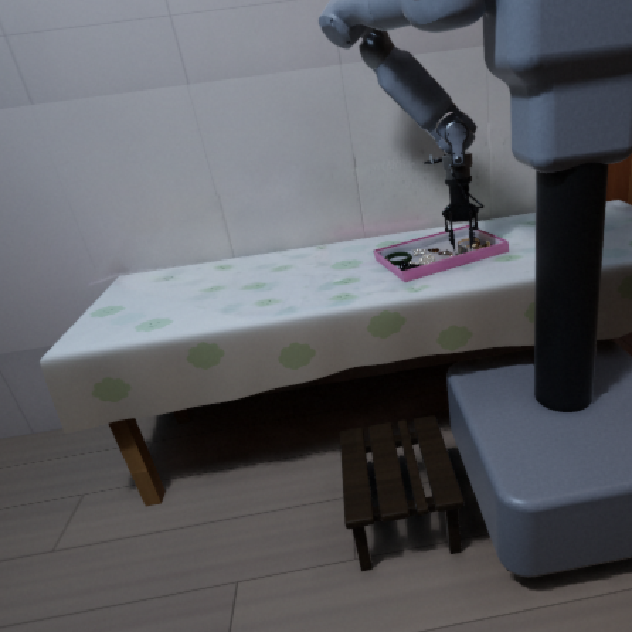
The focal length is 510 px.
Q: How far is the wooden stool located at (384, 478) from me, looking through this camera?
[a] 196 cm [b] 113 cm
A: b
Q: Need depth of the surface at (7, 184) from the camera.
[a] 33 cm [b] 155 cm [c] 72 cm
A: b
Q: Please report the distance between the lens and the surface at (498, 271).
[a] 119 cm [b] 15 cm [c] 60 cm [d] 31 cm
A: a
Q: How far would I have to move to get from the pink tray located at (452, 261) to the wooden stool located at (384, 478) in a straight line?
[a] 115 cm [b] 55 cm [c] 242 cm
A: b
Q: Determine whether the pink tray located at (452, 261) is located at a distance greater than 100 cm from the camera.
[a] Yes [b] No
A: a
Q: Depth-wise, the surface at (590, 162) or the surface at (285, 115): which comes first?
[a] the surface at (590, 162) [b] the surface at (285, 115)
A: a
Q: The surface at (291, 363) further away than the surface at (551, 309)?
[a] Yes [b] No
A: a
